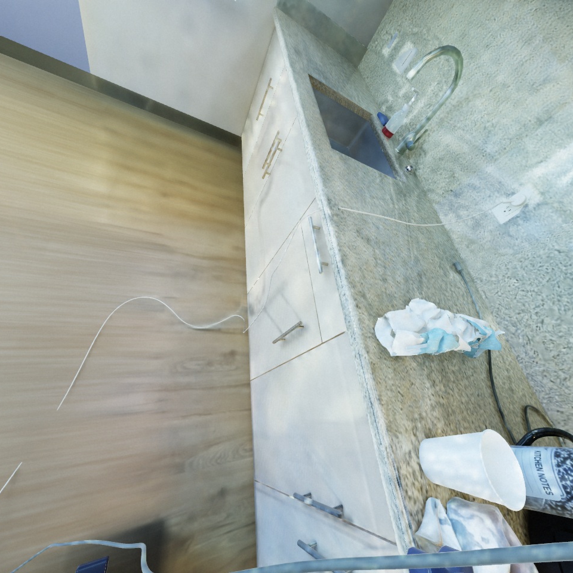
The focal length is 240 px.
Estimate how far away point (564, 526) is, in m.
0.39
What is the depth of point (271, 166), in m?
1.16
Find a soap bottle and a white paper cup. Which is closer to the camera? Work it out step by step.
Soap bottle: pixel (387, 128), depth ≈ 114.3 cm
White paper cup: pixel (473, 474), depth ≈ 31.8 cm
Compare the depths: 31.8 < 114.3
Closer to the camera: white paper cup
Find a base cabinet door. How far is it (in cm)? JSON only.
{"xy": [286, 173], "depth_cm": 97.6}
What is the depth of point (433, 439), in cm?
39.8
